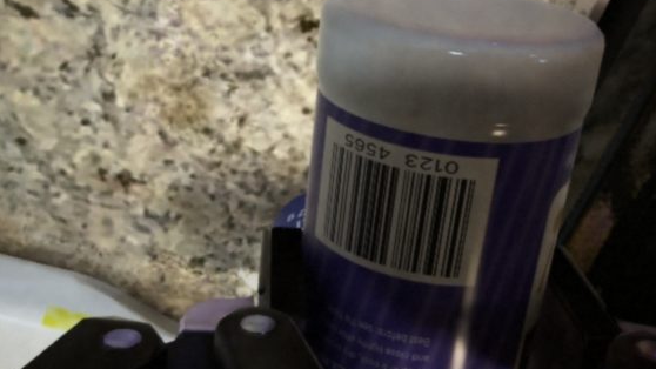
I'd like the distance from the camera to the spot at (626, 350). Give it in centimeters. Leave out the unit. 12.4
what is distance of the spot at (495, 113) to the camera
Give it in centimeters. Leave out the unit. 12.2
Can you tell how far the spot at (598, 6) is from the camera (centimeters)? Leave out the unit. 35.6
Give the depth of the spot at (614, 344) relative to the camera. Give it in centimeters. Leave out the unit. 12.7
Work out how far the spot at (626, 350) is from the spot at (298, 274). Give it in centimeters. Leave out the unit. 5.2
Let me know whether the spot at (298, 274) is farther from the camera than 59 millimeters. yes
